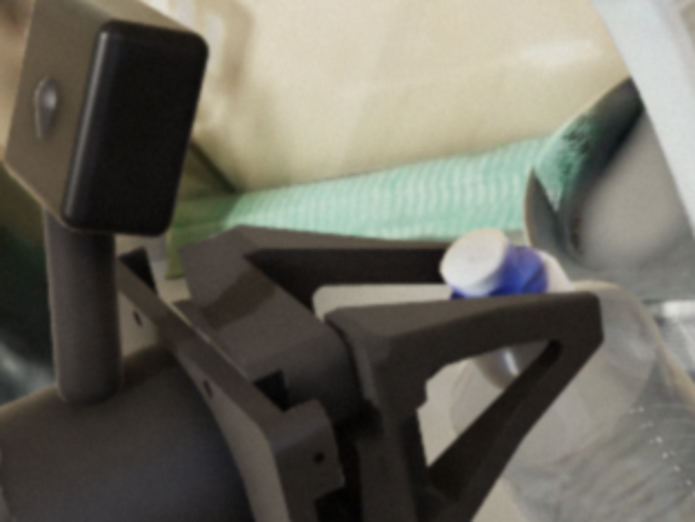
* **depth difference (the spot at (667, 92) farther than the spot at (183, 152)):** 20.3 cm
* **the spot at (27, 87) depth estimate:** 32.1 cm
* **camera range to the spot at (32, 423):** 33.0 cm
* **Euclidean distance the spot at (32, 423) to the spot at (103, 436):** 1.5 cm
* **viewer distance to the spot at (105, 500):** 32.2 cm
